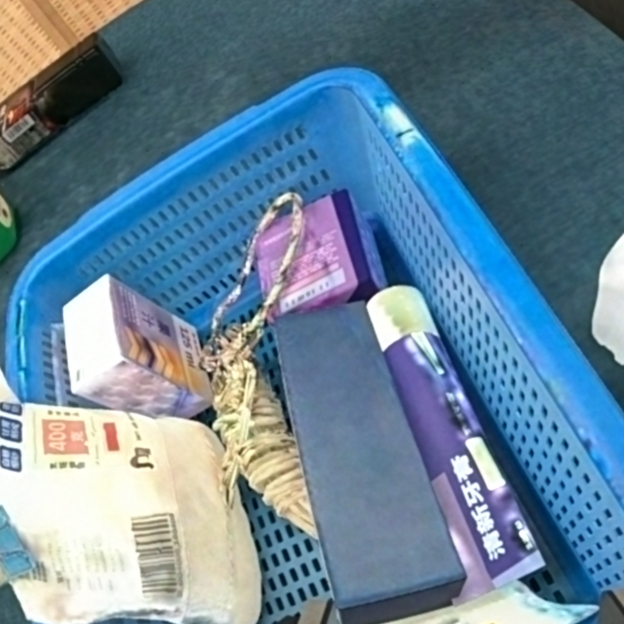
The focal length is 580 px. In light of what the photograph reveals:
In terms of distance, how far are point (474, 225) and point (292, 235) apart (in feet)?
0.416

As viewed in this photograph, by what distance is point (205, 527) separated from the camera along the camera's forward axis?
0.273 m

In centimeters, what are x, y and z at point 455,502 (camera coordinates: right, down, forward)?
(5.9, 8.5, 24.1)

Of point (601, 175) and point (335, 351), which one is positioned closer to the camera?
point (335, 351)

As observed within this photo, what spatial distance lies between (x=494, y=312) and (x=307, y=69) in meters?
0.363

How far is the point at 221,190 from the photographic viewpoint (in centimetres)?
34.3

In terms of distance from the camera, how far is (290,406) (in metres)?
0.268

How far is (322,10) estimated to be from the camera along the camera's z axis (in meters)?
0.532

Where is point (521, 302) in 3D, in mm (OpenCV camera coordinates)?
(77, -2, 204)

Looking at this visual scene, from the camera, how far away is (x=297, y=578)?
0.301 metres

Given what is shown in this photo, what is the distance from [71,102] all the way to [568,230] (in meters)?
0.571

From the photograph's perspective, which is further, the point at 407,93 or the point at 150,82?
the point at 150,82

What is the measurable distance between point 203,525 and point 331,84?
0.242 metres

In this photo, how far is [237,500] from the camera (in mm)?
323

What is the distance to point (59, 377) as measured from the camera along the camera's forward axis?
33.5cm

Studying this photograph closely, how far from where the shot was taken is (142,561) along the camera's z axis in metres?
0.245

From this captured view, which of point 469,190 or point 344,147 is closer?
point 344,147

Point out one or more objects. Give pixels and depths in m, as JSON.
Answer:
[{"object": "white bag", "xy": [178, 560], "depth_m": 0.253}, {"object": "dark drink bottle", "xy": [69, 82], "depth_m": 0.603}, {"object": "dark blue box", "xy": [325, 386], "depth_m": 0.275}]
